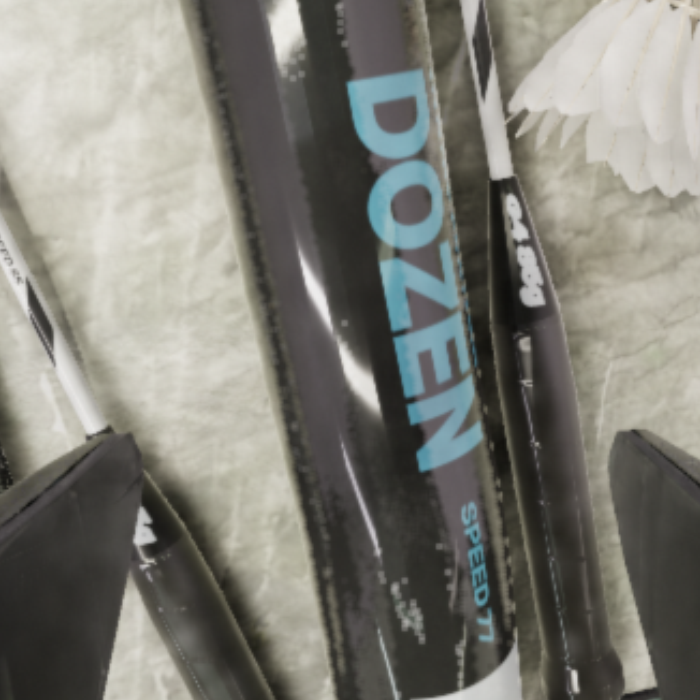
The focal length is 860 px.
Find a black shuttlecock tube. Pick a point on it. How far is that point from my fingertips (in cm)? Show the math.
Where the fingertips would meet: pixel (375, 428), depth: about 14.7 cm
Black shuttlecock tube: pixel (376, 520), depth: about 24.7 cm
Forward = object depth - fingertip depth = 24.7 - 14.7 = 10.0 cm
Right of the fingertips: about -0.1 cm
Down from the fingertips: about 3.1 cm
Straight-line distance = sqrt(forward^2 + right^2 + down^2) = sqrt(10.0^2 + (-0.1)^2 + 3.1^2) = 10.5 cm
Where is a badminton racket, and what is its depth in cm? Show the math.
Location: (166, 578)
Edge pixels: (191, 697), (257, 664)
Size in pixels = sqrt((257 - 191)^2 + (697 - 664)^2) = 74 px
Real size: about 2.6 cm
Distance from the camera = focal length * real size / size in pixels = 860 * 2.6 / 74 = 30.2 cm
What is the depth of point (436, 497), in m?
0.246
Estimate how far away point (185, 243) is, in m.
0.286
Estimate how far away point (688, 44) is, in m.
0.241
